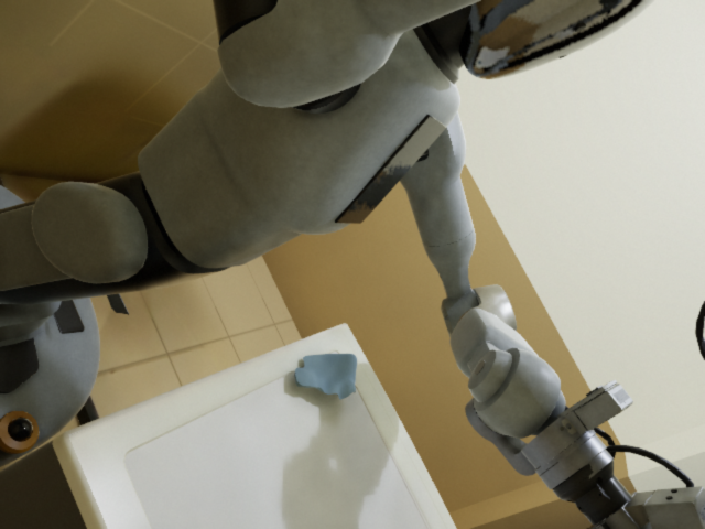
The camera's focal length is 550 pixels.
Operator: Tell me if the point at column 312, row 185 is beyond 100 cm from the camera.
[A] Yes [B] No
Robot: [B]
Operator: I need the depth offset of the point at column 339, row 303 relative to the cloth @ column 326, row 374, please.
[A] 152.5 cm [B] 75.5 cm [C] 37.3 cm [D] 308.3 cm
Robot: [A]
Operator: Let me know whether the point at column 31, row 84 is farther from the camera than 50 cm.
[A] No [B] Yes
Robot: [B]
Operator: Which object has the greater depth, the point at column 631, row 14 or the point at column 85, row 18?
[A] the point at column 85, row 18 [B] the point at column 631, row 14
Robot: [A]
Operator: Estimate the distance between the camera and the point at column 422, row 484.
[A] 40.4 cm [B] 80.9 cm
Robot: [B]
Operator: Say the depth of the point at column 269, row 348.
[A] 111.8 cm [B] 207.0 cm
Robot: [B]
